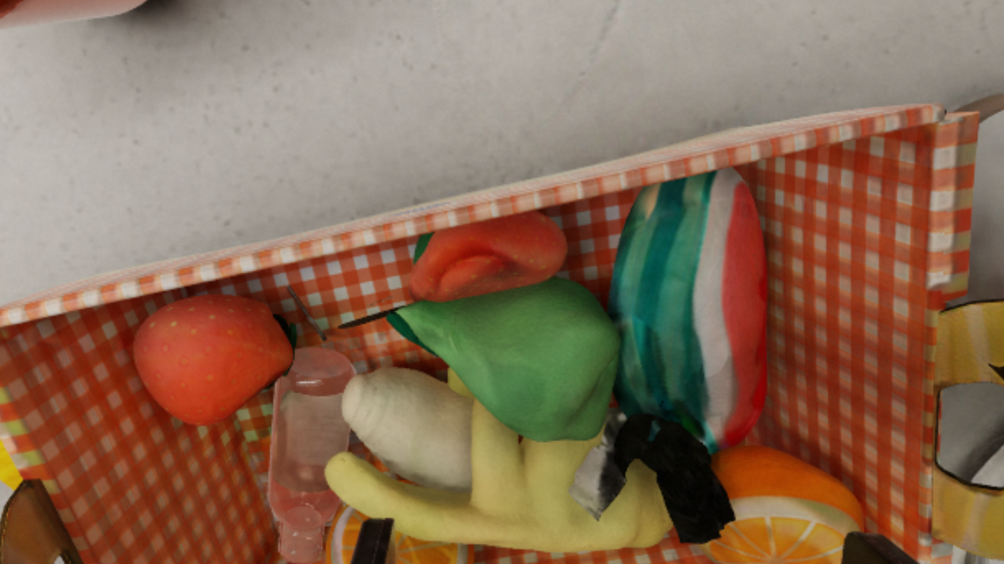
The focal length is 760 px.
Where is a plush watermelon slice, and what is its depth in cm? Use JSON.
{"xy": [693, 306], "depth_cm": 23.4}
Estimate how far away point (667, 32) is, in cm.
26.2
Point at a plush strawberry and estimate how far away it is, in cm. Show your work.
Pixel: (249, 349)
Edges: (149, 394), (269, 309)
Apparent size = sqrt((269 - 149)^2 + (394 - 309)^2) = 147 px
Physical size: about 5.0 cm
Depth = focal length * physical size / apparent size = 760 * 5.0 / 147 = 25.9 cm
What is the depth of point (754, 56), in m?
0.27
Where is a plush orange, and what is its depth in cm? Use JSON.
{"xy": [779, 503], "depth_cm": 24.0}
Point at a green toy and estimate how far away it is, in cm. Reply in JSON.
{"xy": [537, 357], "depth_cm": 23.8}
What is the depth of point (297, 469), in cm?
29.5
